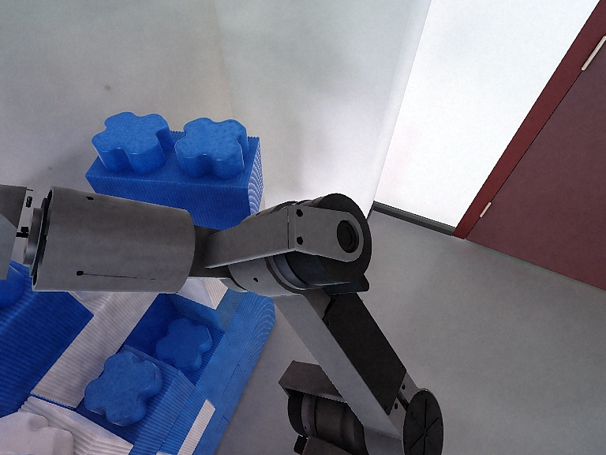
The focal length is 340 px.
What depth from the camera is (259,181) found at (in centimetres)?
75.0

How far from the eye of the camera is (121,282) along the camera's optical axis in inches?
9.26

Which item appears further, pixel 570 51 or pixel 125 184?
pixel 570 51

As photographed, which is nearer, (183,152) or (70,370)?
(183,152)

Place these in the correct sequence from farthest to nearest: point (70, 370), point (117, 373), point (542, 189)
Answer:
point (542, 189), point (117, 373), point (70, 370)

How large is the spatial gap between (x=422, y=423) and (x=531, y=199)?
1.584 meters

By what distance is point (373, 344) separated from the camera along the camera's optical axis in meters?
0.313

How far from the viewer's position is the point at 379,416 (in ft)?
1.043

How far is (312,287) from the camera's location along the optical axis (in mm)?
253

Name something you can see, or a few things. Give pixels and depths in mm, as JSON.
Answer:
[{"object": "blue block", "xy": [122, 403], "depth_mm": 658}]

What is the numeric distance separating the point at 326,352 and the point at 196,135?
47.8cm

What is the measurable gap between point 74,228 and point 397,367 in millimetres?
298

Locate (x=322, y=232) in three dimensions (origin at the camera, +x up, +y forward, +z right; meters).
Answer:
(-0.003, 0.221, 0.013)

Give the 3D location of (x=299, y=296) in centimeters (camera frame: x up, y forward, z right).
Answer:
(-5.6, 27.2, -0.3)

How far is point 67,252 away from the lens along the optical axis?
206mm

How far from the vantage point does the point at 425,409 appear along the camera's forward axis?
1.152 ft

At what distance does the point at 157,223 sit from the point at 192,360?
2.360 feet

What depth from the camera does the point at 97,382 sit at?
67.9 cm
